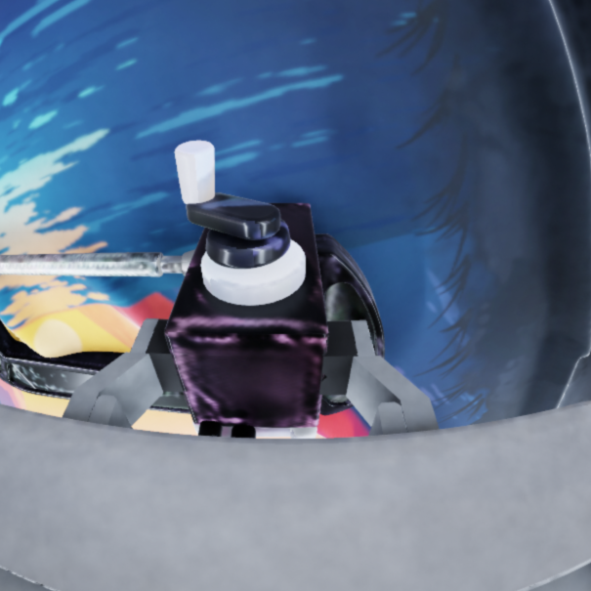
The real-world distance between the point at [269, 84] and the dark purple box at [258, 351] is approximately 10.4 cm.
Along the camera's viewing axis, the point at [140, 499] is 5.4 cm out.
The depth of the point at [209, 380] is 10.3 cm.
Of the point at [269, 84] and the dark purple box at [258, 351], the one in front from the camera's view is the dark purple box at [258, 351].
